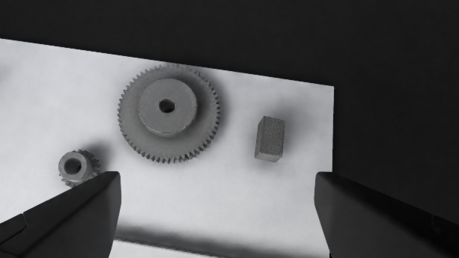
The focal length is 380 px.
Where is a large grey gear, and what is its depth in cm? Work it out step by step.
Position in the image: (162, 132)
Edges: (119, 106), (219, 120)
Size in the image = √((219 − 119)² + (120 − 106)²) = 101 px
Actual size ≈ 6.2 cm
Depth = focal length × actual size / size in the image = 380 × 6.2 / 101 = 23.3 cm
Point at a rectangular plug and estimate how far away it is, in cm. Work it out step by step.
Position in the image: (268, 143)
Edges: (267, 160), (272, 117)
Size in the image = √((272 − 267)² + (160 − 117)²) = 43 px
Actual size ≈ 2.5 cm
Depth = focal length × actual size / size in the image = 380 × 2.5 / 43 = 22.1 cm
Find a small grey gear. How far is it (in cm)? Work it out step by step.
Position in the image: (89, 170)
Edges: (59, 175), (94, 157)
Size in the image = √((94 − 59)² + (175 − 157)²) = 39 px
Actual size ≈ 2.2 cm
Depth = focal length × actual size / size in the image = 380 × 2.2 / 39 = 21.4 cm
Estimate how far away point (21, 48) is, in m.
0.257
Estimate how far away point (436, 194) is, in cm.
22.5
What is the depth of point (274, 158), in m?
0.208
